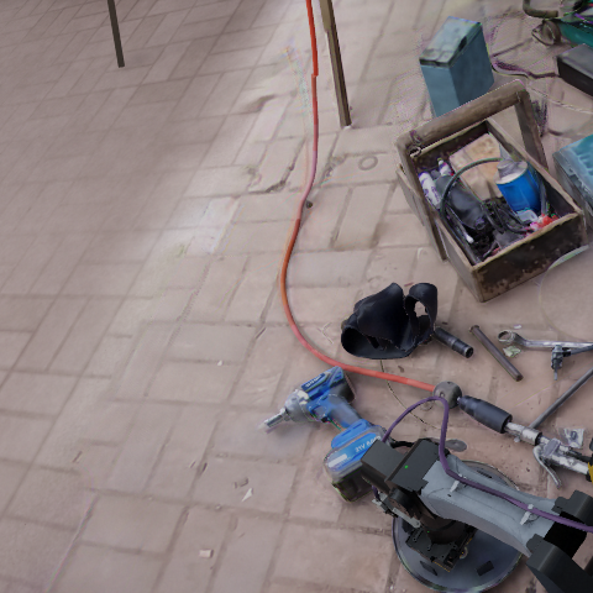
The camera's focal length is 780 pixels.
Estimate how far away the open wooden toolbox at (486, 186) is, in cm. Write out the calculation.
Physical span ~ 33.2 cm
Edges: (450, 111), (531, 278)
Span in the image = sqrt((531 - 450)**2 + (278 - 111)**2) = 186 px
Distance from the camera = focal length * physical span / span in the image = 780 * 33.2 / 186 = 139.2 cm
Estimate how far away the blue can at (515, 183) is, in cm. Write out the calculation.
Physical span ~ 10.3 cm
Edges: (504, 159), (527, 209)
Span in the image = sqrt((527 - 504)**2 + (209 - 159)**2) = 55 px
Distance from the camera = focal length * physical span / span in the image = 780 * 10.3 / 55 = 146.1 cm
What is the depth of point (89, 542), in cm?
140.3
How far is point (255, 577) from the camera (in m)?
1.236
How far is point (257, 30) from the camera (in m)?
2.459
